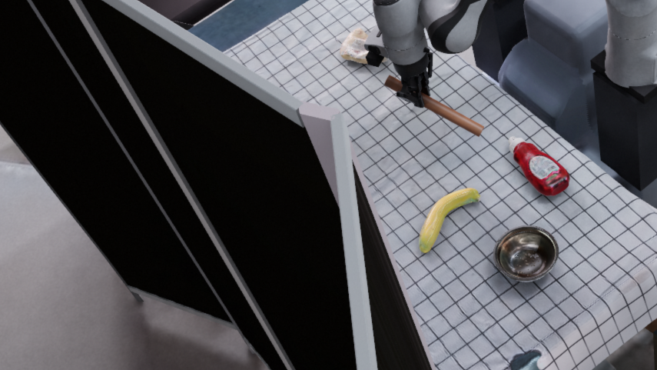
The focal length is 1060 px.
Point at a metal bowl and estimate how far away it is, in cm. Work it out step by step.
Pixel: (516, 253)
Endpoints: (493, 253), (558, 253)
Size in pixels = 558 − 493 = 65 px
True size ≈ 13.2 cm
Distance = focal length × true size / size in pixels = 1060 × 13.2 / 65 = 215.3 cm
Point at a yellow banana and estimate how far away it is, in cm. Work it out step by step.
Pixel: (439, 211)
Endpoints: (418, 240), (471, 187)
Size in pixels = √((471 − 418)² + (240 − 187)²) = 75 px
True size ≈ 16.7 cm
Distance = focal length × true size / size in pixels = 1060 × 16.7 / 75 = 236.0 cm
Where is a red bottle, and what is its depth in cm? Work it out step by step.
Pixel: (539, 165)
Endpoints: (517, 145), (563, 191)
Size in pixels = √((563 − 517)² + (191 − 145)²) = 65 px
True size ≈ 14.9 cm
Distance = focal length × true size / size in pixels = 1060 × 14.9 / 65 = 243.0 cm
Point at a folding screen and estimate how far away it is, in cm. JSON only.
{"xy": [157, 134], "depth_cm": 168.3}
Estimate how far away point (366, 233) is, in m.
1.156
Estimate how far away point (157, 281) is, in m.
3.030
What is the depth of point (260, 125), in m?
1.278
